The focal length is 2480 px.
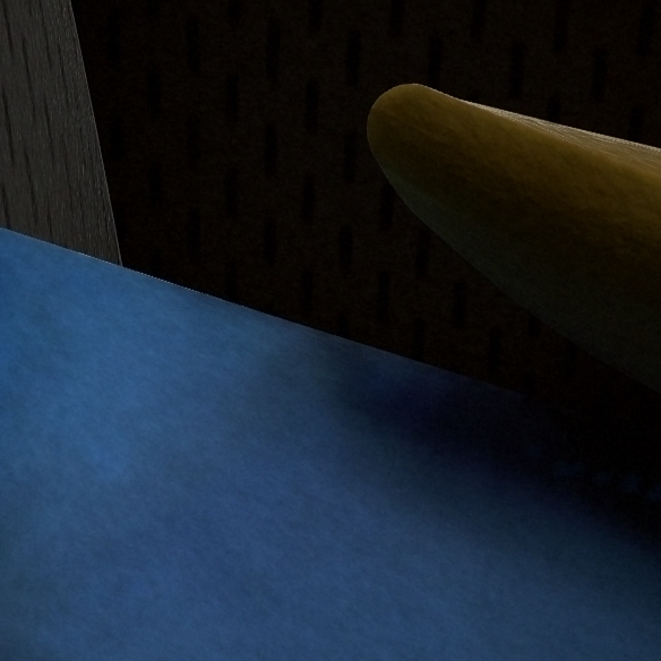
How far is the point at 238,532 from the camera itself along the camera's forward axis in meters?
0.347

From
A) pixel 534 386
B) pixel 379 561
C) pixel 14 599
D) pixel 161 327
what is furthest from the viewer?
pixel 534 386

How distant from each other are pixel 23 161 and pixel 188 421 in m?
0.120

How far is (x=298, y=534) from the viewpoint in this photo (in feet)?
1.148

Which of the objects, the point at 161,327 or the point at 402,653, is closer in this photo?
the point at 402,653

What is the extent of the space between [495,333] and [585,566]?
0.707 ft

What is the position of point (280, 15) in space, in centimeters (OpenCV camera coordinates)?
(-1.1, -6.9, 54.8)

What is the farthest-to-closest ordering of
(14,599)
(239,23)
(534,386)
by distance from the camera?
(534,386) > (239,23) > (14,599)

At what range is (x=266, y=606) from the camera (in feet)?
1.107

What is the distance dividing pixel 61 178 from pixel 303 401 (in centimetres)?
13.5

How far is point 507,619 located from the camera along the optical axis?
0.352m

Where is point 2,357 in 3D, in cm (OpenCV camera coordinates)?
(-4.8, 0.4, 36.3)

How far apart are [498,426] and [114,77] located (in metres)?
0.197

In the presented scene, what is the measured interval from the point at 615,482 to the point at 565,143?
0.071 meters

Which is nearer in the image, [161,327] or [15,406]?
[15,406]

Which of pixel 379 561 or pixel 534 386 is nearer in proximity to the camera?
pixel 379 561

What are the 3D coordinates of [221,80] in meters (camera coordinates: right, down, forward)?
(-0.025, -0.056, 0.559)

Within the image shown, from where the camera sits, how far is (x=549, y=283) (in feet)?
1.188

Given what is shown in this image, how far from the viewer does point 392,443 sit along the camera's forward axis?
378 mm

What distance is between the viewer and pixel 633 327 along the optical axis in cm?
36.4

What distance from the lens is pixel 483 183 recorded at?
349mm

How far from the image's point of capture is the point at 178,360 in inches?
14.74

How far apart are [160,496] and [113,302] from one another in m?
0.044
